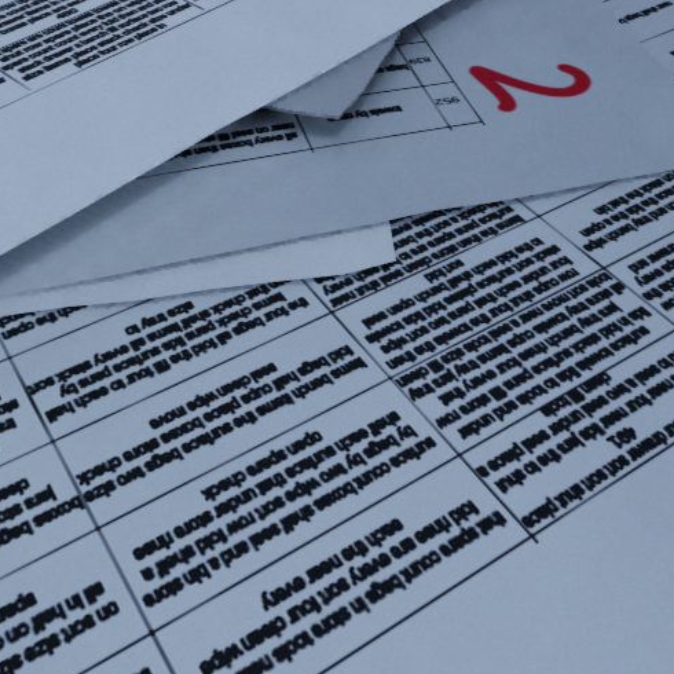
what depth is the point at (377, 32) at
Approximately 7.0 in.
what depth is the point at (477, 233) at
Approximately 5.9 in.
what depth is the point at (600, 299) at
Approximately 5.5 in.
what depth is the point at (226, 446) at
Approximately 4.7 in.
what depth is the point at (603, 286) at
Approximately 5.6 in.
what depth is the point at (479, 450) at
Approximately 4.7 in.
